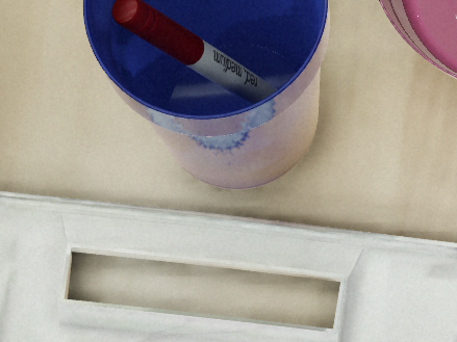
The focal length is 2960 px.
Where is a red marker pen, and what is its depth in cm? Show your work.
Pixel: (236, 80)
Edges: (224, 89), (240, 64)
Apparent span = √((240 − 224)² + (89 − 64)²) = 30 px
Real span ≈ 1.2 cm
Distance = focal length × real span ÷ apparent span = 2960 × 1.2 ÷ 30 = 118.4 cm
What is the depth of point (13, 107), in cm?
120.1
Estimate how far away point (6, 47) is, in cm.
120.9
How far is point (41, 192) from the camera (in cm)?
118.9
